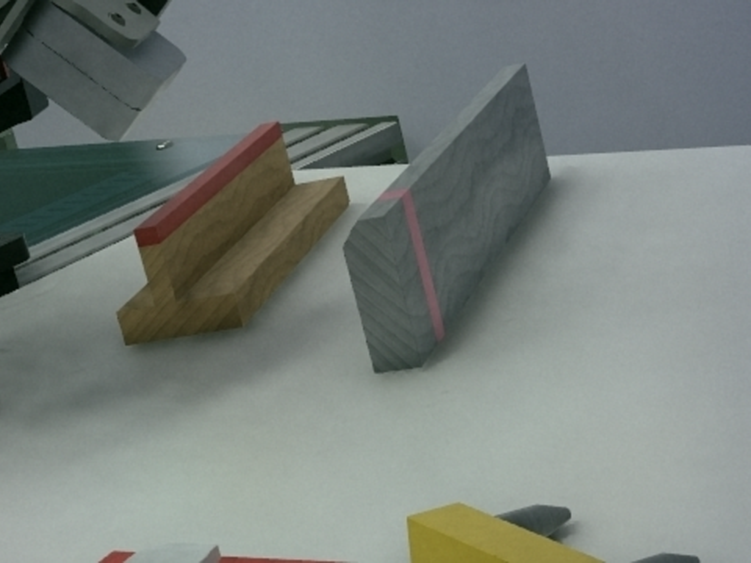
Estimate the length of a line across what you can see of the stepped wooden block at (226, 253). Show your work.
True size ≈ 4.6 cm
Opposite edges: (167, 201), (272, 293)
Apparent size = √((272 − 167)² + (293 − 201)²) = 140 px
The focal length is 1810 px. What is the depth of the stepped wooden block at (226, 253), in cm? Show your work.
Distance from the camera = focal length × true size ÷ apparent size = 1810 × 4.6 ÷ 140 = 59.5 cm
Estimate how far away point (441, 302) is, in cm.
51.7
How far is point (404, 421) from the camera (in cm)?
45.8
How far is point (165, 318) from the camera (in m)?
0.583
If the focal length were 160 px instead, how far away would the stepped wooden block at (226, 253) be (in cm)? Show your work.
Distance from the camera = focal length × true size ÷ apparent size = 160 × 4.6 ÷ 140 = 5.3 cm
